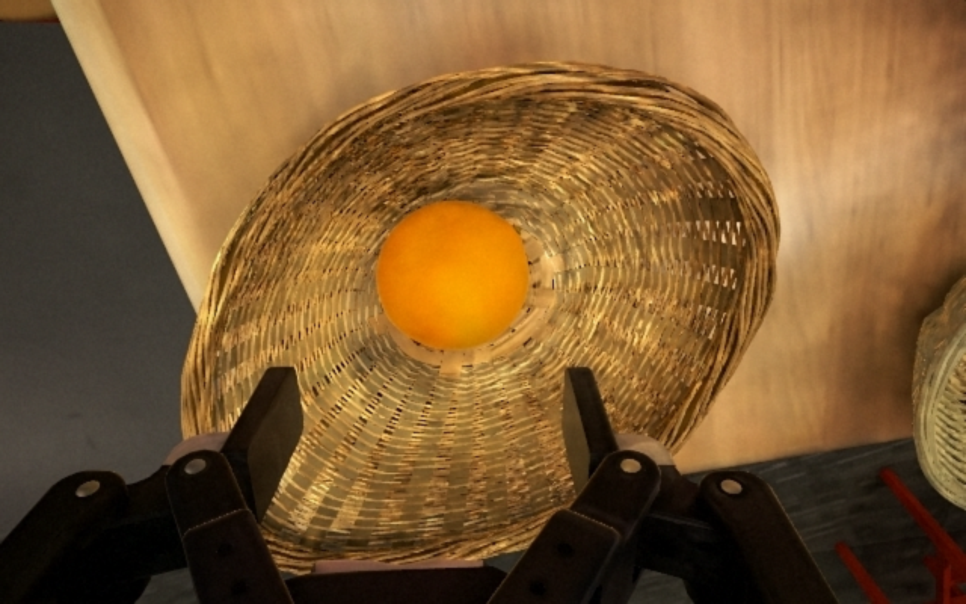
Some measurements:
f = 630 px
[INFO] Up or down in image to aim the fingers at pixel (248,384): Down
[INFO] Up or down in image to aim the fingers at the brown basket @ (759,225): Up
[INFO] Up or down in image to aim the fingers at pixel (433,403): Down
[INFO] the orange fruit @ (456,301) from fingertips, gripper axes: Right: 0.5 centimetres, then up: 0.4 centimetres, then forward: 4.1 centimetres
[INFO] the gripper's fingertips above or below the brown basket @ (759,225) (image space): Below
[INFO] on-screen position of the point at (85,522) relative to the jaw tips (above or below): Below
